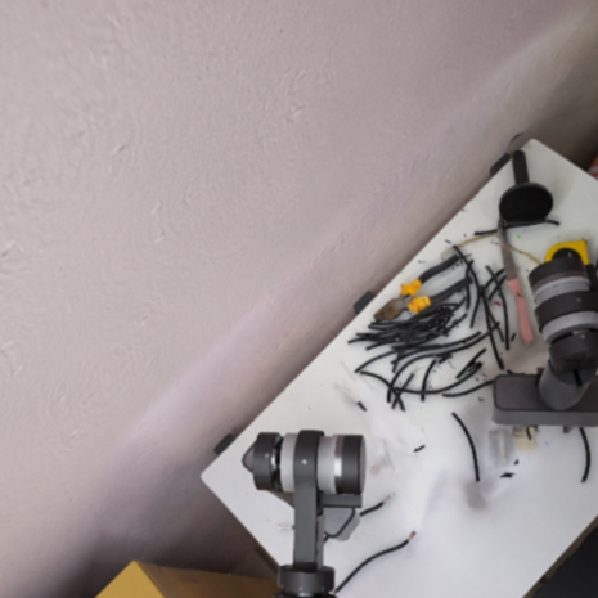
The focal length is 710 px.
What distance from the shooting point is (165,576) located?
964 millimetres

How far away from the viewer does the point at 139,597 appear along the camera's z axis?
34.79 inches

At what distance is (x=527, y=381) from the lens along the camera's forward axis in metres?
0.832

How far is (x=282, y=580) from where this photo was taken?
0.625m

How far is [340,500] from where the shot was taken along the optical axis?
2.118 ft

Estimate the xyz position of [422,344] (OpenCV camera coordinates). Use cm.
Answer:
(18.4, 6.9, 105.0)

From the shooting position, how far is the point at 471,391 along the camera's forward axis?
3.298 ft

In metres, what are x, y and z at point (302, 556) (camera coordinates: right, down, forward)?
(0.003, 0.235, 0.629)

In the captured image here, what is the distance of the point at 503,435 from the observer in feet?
3.189

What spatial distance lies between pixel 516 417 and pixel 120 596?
55.2cm

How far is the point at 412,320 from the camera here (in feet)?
3.477

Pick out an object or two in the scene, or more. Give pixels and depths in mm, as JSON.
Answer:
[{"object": "knife", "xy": [507, 261], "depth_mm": 1073}]
